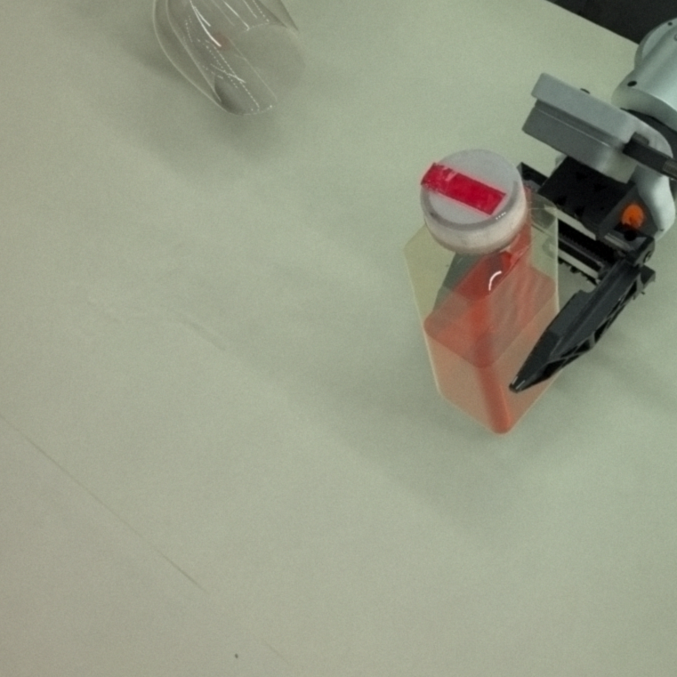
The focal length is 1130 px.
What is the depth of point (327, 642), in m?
0.515
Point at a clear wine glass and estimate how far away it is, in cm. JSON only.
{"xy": [212, 26], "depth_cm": 57.3}
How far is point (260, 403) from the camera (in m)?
0.581
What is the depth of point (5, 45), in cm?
73.4
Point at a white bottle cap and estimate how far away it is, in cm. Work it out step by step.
Position in the image: (480, 176)
Edges: (422, 210), (522, 185)
Apparent size = √((522 - 422)² + (210 - 185)²) = 103 px
Actual size ≈ 3.8 cm
Depth = focal length · actual size / apparent size = 1130 · 3.8 / 103 = 41.7 cm
